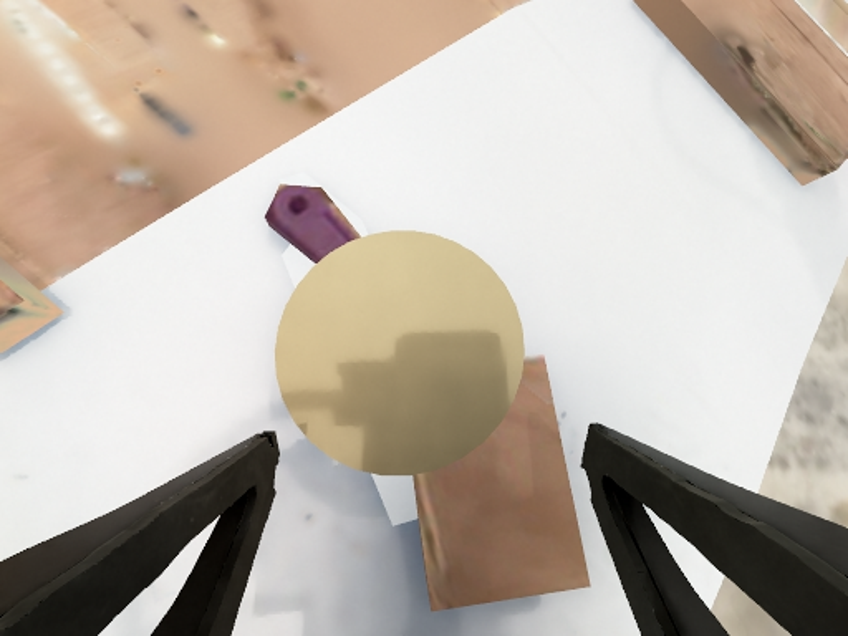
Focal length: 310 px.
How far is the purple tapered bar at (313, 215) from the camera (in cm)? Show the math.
Real size ≈ 3.2 cm
Endpoints: (285, 239), (332, 201)
Size in pixels = √((332 - 285)² + (239 - 201)²) = 60 px
Depth = focal length × real size / size in pixels = 310 × 3.2 / 60 = 16.5 cm
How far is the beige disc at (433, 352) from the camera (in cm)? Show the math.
Real size ≈ 9.9 cm
Endpoints: (274, 352), (525, 352)
Size in pixels = 525 - 274 = 251 px
Depth = focal length × real size / size in pixels = 310 × 9.9 / 251 = 12.2 cm
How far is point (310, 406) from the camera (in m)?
0.119
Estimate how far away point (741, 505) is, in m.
0.050
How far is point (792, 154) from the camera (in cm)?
27.9
